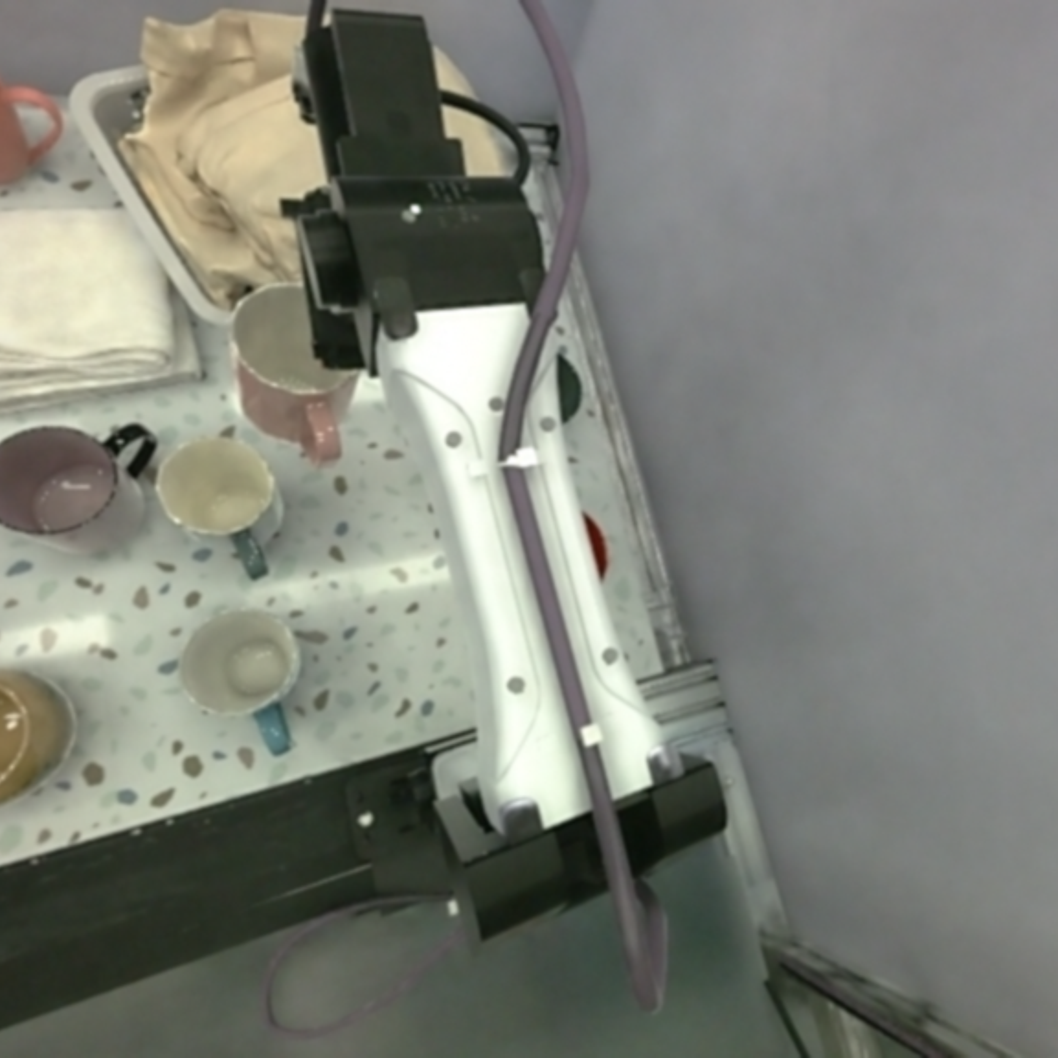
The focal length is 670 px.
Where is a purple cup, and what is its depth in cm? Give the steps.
Pixel: (57, 487)
Edges: (64, 426), (69, 550)
Span in the image = sqrt((69 - 64)^2 + (550 - 426)^2) = 124 px
True span ≈ 10.2 cm
Depth = focal length * true span / span in the image = 670 * 10.2 / 124 = 55.1 cm
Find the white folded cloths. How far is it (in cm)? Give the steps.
Pixel: (41, 289)
Edges: (44, 209), (75, 401)
Span in the image = sqrt((75 - 44)^2 + (401 - 209)^2) = 194 px
True span ≈ 18.0 cm
Depth = focal length * true span / span in the image = 670 * 18.0 / 194 = 62.2 cm
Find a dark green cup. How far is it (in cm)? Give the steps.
Pixel: (199, 474)
Edges: (171, 453), (275, 531)
Span in the image = sqrt((275 - 171)^2 + (531 - 453)^2) = 130 px
True span ≈ 10.4 cm
Depth = focal length * true span / span in the image = 670 * 10.4 / 130 = 53.6 cm
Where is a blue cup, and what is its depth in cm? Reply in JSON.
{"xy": [228, 654], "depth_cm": 59.1}
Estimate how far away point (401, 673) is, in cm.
65.0
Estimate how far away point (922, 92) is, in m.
0.410
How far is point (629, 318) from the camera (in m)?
0.802
